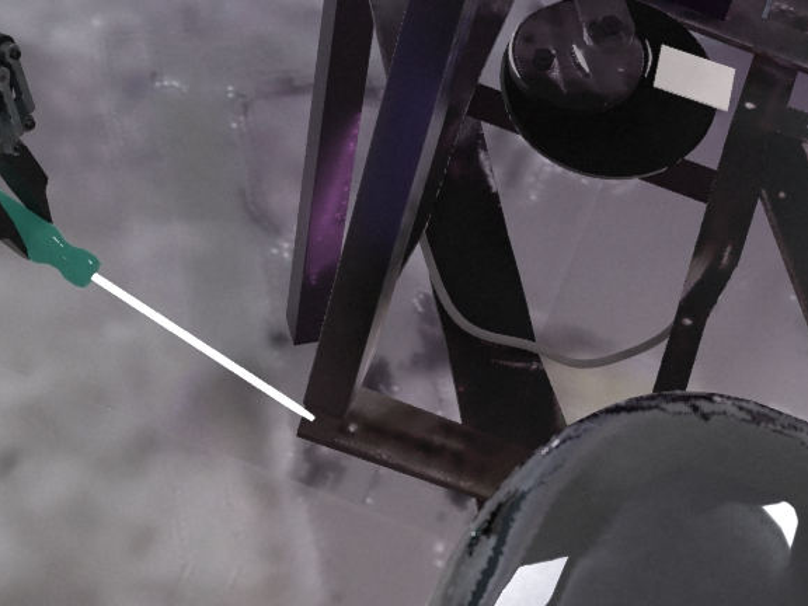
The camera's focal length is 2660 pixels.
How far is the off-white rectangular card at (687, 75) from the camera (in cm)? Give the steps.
Actual size: about 4.3 cm
Edges: (658, 66), (730, 90)
Apparent size = sqrt((730 - 658)^2 + (90 - 66)^2) = 76 px
Distance = focal length * actual size / apparent size = 2660 * 4.3 / 76 = 150.5 cm
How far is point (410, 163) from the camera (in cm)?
124.2
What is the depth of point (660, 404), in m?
0.657
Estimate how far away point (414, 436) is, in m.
1.429
